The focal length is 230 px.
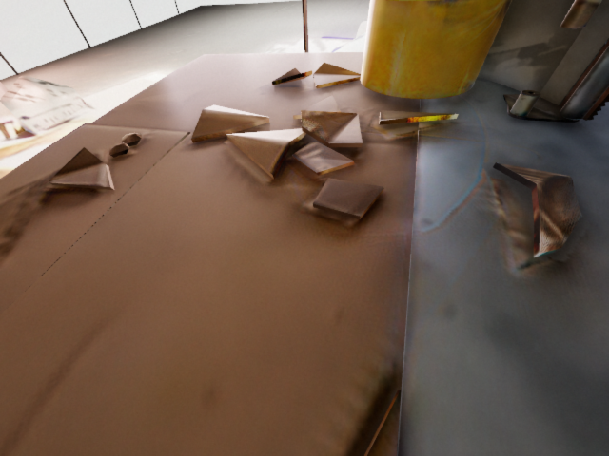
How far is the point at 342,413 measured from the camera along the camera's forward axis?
0.068 meters

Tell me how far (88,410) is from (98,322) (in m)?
0.030

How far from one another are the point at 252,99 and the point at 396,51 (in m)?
0.122

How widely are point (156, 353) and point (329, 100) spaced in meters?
0.197

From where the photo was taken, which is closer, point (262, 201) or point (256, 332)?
point (256, 332)

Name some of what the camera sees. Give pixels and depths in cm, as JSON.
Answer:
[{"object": "cardboard offcut", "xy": [82, 171], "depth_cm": 14.8}, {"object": "folded cardboard scrap", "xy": [556, 218], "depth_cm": 9.7}]

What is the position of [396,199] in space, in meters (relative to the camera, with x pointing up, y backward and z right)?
(0.015, -0.119, 0.047)

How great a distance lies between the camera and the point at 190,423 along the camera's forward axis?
0.228ft

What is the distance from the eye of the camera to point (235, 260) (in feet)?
0.338

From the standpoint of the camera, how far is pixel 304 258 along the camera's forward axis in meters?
0.101

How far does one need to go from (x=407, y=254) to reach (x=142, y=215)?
0.445ft

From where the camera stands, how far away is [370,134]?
160mm

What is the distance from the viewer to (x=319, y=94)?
20.8 cm

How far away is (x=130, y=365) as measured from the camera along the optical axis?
80 mm

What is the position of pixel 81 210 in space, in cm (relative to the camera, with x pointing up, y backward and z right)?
(1.0, -13.0, -12.5)

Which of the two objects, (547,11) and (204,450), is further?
(547,11)

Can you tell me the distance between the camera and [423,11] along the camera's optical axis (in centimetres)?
14.2

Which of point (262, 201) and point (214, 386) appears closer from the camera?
point (214, 386)
